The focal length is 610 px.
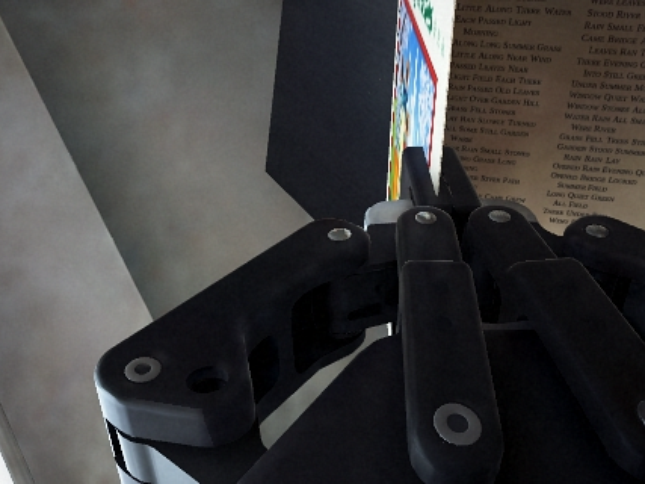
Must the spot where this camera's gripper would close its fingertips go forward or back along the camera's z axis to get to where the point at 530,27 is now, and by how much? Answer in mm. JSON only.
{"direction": "forward", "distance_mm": 66}

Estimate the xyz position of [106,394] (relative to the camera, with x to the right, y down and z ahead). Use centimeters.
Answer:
(-3.1, 2.1, 8.6)

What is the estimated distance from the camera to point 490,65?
9.71 inches

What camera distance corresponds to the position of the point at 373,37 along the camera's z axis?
442 mm

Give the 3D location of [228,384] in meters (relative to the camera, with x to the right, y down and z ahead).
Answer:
(-0.013, 0.020, 0.085)

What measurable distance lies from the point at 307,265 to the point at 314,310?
0.018m

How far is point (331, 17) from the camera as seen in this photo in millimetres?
472

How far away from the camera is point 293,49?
0.524 m

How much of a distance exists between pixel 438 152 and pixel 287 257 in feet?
0.146

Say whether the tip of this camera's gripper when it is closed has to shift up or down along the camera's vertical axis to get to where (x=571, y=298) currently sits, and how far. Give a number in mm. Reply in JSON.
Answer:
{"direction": "down", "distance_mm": 27}

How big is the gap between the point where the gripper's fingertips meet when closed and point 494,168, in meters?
0.113

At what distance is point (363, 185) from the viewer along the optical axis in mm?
511

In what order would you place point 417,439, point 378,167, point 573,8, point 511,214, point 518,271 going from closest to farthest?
point 417,439 → point 518,271 → point 511,214 → point 573,8 → point 378,167

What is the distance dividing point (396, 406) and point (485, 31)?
196mm

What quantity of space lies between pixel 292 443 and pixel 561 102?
21.4cm

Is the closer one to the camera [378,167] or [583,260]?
[583,260]

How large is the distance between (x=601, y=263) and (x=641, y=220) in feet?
0.583

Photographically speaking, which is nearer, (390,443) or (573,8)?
(390,443)

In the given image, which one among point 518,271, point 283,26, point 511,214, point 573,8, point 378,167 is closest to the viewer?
point 518,271

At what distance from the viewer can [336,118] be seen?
20.08 inches

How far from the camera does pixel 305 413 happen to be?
0.086m

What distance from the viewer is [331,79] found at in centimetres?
49.7

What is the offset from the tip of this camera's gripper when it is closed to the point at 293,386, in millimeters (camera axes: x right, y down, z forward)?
(-34, 46, -52)

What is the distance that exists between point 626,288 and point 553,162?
14.8 cm

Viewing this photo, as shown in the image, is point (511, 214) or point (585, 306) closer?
point (585, 306)

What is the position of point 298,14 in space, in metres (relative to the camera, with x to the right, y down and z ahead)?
(-0.020, -0.188, 0.503)

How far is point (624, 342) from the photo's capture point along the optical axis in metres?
0.086
